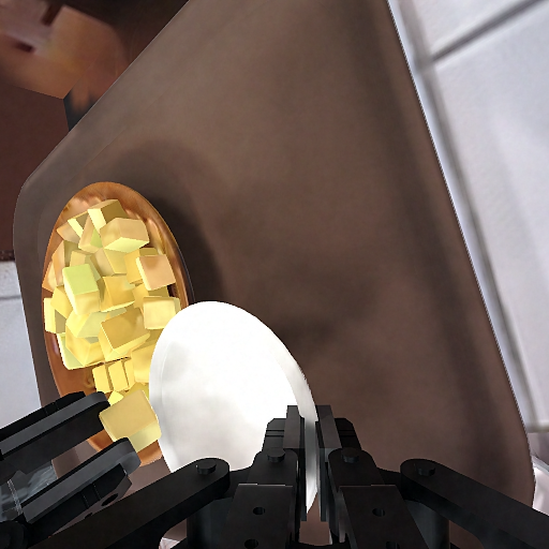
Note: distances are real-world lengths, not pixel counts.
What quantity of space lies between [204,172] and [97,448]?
0.706 ft

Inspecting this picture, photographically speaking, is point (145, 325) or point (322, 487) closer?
point (322, 487)

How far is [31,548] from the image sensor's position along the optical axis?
0.252 ft

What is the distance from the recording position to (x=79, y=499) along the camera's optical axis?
0.138m

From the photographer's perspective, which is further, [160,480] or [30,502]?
[30,502]

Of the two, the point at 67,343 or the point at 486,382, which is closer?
the point at 486,382

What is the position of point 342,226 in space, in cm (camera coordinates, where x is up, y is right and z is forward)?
(2.3, 3.3, 18.9)

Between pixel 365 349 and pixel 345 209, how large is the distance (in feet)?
0.218

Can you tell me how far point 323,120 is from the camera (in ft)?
0.631

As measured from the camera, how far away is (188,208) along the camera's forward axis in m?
0.256

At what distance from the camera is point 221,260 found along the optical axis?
241mm

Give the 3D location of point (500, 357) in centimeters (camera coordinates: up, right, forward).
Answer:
(-3.0, 8.0, 14.1)

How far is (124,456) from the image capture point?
14.6 centimetres

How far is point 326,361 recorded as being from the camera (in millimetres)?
199

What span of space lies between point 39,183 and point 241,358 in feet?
0.976

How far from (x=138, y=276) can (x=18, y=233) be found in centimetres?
23.2

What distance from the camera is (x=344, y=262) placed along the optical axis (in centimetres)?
19.0

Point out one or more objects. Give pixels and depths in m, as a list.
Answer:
- potato cube (124,234): 0.235 m
